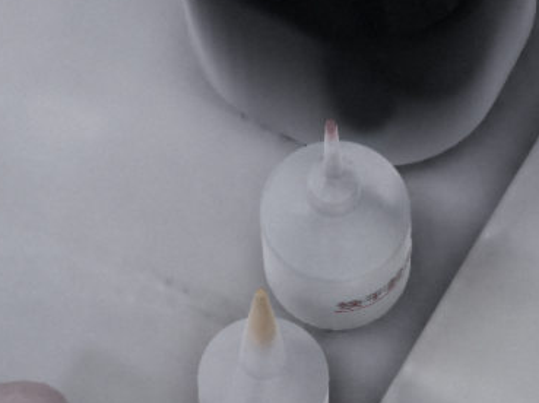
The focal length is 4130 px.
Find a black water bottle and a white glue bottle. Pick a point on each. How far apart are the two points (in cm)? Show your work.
Black water bottle: pixel (320, 62), depth ≈ 123.8 cm
White glue bottle: pixel (304, 265), depth ≈ 125.1 cm
Difference across the image ≈ 6.2 cm
Depth difference = 125.1 − 123.8 = 1.3 cm
Total distance = √(difference across the image² + depth difference²) = √(6.2² + 1.3²) = 6.3 cm
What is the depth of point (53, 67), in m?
1.337
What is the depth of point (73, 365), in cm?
130.0
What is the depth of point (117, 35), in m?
1.340
